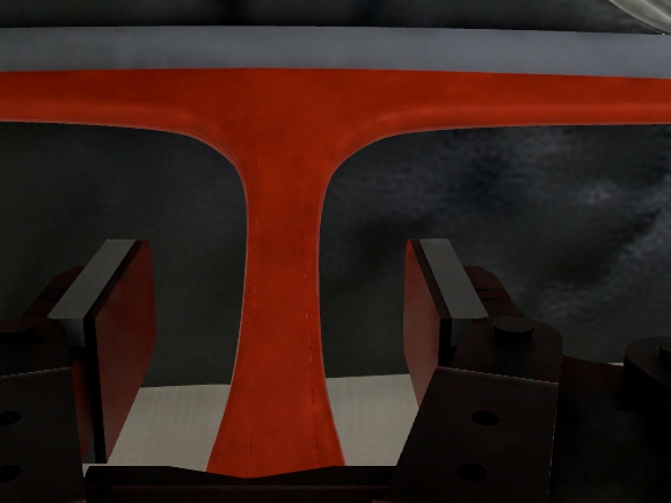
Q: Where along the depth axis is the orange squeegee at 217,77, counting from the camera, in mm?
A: ~213 millimetres
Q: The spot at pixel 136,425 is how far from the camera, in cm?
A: ~27.7 centimetres
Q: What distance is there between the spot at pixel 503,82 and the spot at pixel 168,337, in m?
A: ~0.138 metres
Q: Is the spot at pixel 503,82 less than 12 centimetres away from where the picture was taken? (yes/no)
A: no
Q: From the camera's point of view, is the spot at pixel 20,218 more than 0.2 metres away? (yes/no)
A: yes
